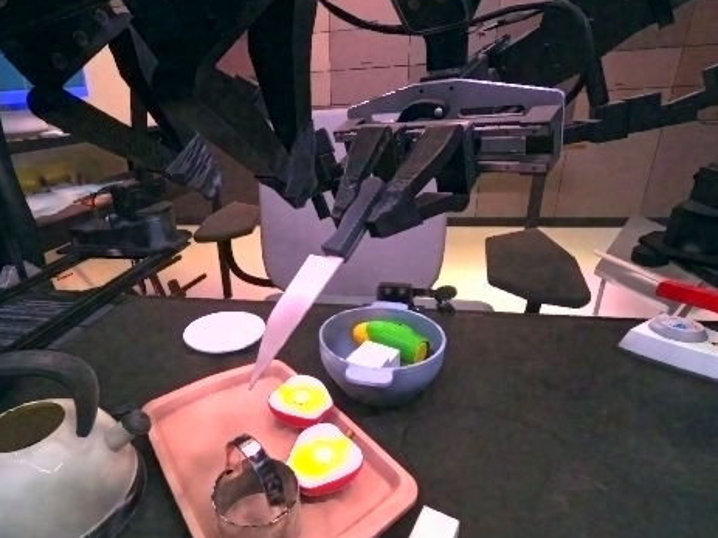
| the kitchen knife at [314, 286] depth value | 23 centimeters |
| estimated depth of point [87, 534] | 25 centimeters |
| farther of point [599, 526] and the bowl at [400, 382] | The bowl at [400, 382] |
